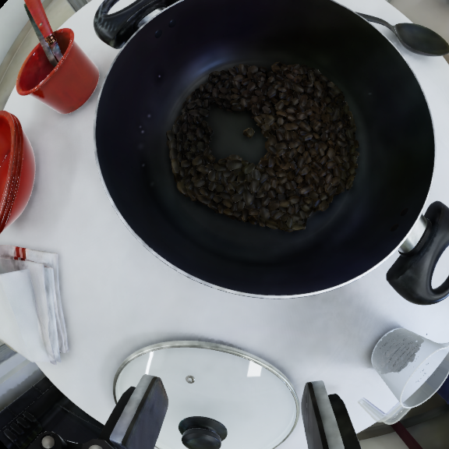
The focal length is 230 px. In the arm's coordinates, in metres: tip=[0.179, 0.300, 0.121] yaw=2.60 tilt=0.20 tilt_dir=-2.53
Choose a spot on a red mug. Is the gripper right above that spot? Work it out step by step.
Red mug: at (60, 89)
Going straight down, the gripper lands at: (234, 290)
Gap right in the image ≈ -0.194 m
Gap up in the image ≈ 0.216 m
Image right, in the arm's axes = (cos(yaw), sin(yaw)) = (cos(2.60), sin(2.60)) = (-0.857, 0.516)
Image up, in the arm's axes = (-sin(yaw), cos(yaw)) = (-0.516, -0.857)
Move = gap right * image right + gap up * image up = -0.194 * (-0.857, 0.516) + 0.216 * (-0.516, -0.857) = (0.055, -0.285) m
New position = tip + move = (0.179, 0.300) + (0.055, -0.285) = (0.234, 0.015) m
Length of the move = sqrt(0.055^2 + (-0.285)^2) = 0.290 m
Lined up (within 0.02 m)? 0.290 >= 0.02, so no
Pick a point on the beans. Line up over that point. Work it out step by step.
Beans: at (249, 171)
Going straight down, the gripper lands at: (234, 290)
Gap right in the image ≈ 0.016 m
Gap up in the image ≈ 0.117 m
Image right, in the arm's axes = (cos(yaw), sin(yaw)) = (cos(2.60), sin(2.60)) = (-0.857, 0.516)
Image up, in the arm's axes = (-sin(yaw), cos(yaw)) = (-0.516, -0.857)
Move = gap right * image right + gap up * image up = 0.016 * (-0.857, 0.516) + 0.117 * (-0.516, -0.857) = (-0.074, -0.092) m
New position = tip + move = (0.179, 0.300) + (-0.074, -0.092) = (0.105, 0.208) m
Length of the move = sqrt((-0.074)^2 + (-0.092)^2) = 0.118 m
Lined up to begin with (within 0.02 m)? 0.118 >= 0.02, so no
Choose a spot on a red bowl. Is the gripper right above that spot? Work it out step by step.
Red bowl: at (0, 179)
Going straight down, the gripper lands at: (234, 290)
Gap right in the image ≈ -0.341 m
Gap up in the image ≈ 0.132 m
Image right, in the arm's axes = (cos(yaw), sin(yaw)) = (cos(2.60), sin(2.60)) = (-0.857, 0.516)
Image up, in the arm's axes = (-sin(yaw), cos(yaw)) = (-0.516, -0.857)
Move = gap right * image right + gap up * image up = -0.341 * (-0.857, 0.516) + 0.132 * (-0.516, -0.857) = (0.224, -0.289) m
New position = tip + move = (0.179, 0.300) + (0.224, -0.289) = (0.403, 0.011) m
Length of the move = sqrt(0.224^2 + (-0.289)^2) = 0.366 m
Lined up (within 0.02 m)? 0.366 >= 0.02, so no
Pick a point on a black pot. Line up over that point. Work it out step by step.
Black pot: at (154, 37)
Going straight down, the gripper lands at: (234, 290)
Gap right in the image ≈ -0.066 m
Gap up in the image ≈ 0.220 m
Image right, in the arm's axes = (cos(yaw), sin(yaw)) = (cos(2.60), sin(2.60)) = (-0.857, 0.516)
Image up, in the arm's axes = (-sin(yaw), cos(yaw)) = (-0.516, -0.857)
Move = gap right * image right + gap up * image up = -0.066 * (-0.857, 0.516) + 0.220 * (-0.516, -0.857) = (-0.057, -0.223) m
New position = tip + move = (0.179, 0.300) + (-0.057, -0.223) = (0.122, 0.077) m
Length of the move = sqrt((-0.057)^2 + (-0.223)^2) = 0.230 m
Lined up to begin with (within 0.02 m)? 0.230 >= 0.02, so no
